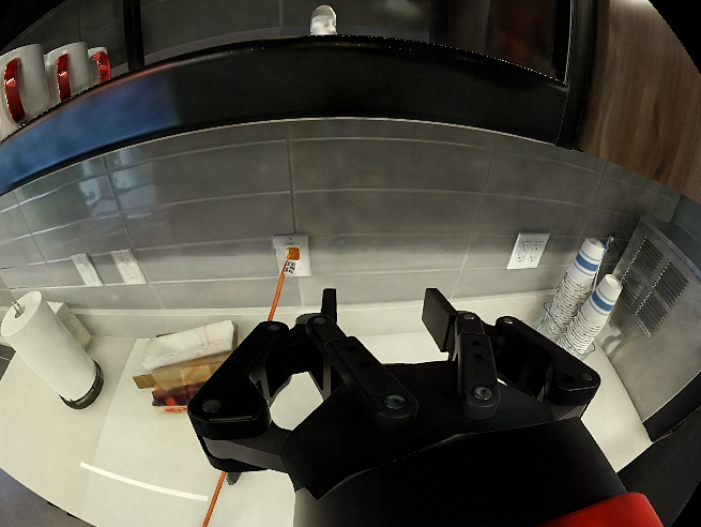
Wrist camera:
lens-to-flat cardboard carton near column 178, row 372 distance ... 56.8 cm
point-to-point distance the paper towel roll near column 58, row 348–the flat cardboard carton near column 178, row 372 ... 33.4 cm
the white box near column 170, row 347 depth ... 56.9 cm
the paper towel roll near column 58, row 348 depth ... 41.5 cm
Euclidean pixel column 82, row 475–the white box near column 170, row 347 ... 44.8 cm
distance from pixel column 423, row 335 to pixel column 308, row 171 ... 54.3 cm
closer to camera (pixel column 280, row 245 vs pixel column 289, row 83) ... pixel column 289, row 83
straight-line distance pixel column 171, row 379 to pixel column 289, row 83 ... 70.2 cm
